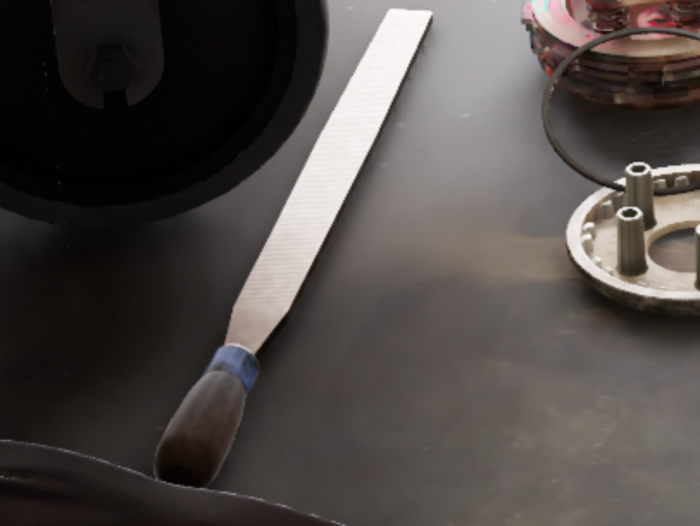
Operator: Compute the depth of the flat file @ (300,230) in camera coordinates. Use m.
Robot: 2.24
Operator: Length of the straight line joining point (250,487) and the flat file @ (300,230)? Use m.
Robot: 0.18
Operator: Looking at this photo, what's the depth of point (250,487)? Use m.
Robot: 2.10
